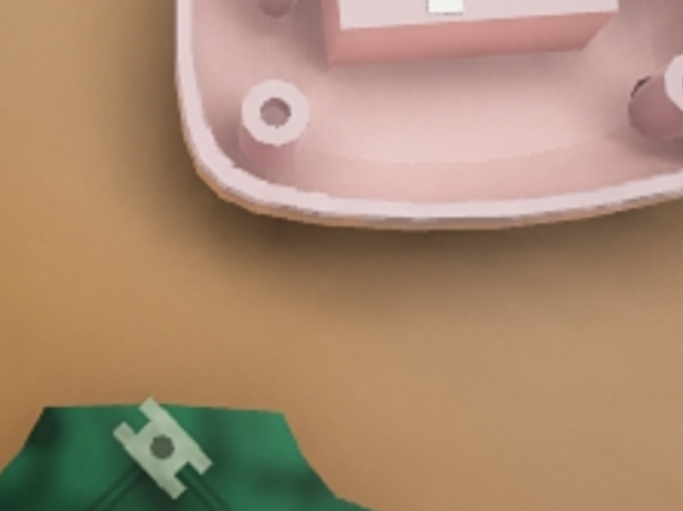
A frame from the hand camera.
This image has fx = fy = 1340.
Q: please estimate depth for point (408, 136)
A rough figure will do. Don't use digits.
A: thirteen centimetres
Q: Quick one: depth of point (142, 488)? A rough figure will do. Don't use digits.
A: twelve centimetres
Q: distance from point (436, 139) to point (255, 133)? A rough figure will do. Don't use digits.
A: two centimetres
